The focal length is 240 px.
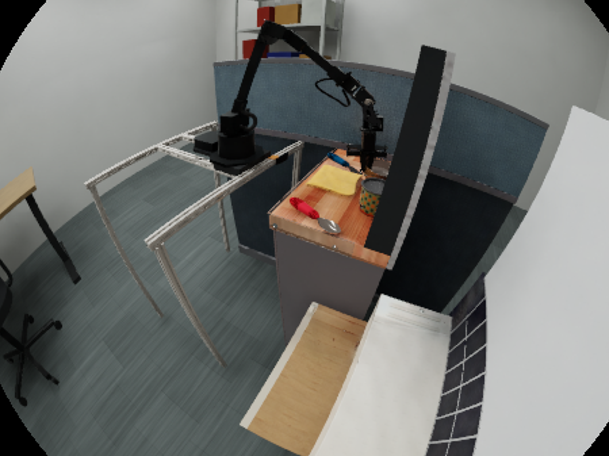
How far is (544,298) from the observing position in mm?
158

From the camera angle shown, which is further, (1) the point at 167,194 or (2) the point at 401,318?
(1) the point at 167,194

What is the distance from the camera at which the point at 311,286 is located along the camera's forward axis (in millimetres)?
585

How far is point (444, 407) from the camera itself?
264 millimetres

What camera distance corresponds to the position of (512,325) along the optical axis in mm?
203

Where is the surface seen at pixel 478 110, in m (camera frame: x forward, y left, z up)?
(0.502, -0.486, 0.334)

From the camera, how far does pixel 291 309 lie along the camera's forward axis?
0.708m

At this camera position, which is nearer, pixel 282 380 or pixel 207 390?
pixel 282 380

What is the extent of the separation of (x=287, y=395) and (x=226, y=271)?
986 millimetres

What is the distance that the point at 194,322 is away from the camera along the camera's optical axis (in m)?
0.597

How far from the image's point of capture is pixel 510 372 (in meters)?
0.163

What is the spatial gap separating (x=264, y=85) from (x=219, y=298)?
1009 mm

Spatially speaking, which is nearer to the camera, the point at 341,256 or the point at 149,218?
the point at 341,256

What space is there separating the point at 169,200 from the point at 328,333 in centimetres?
183.0

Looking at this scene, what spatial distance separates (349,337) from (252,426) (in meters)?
0.304

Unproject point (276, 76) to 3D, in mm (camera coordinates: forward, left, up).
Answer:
(707, 99, 512)

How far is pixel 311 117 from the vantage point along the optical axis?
0.752 metres

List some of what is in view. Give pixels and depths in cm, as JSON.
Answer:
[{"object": "spoon", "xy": [332, 226], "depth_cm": 46.6}, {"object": "yellow cloth", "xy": [347, 180], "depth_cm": 58.9}]
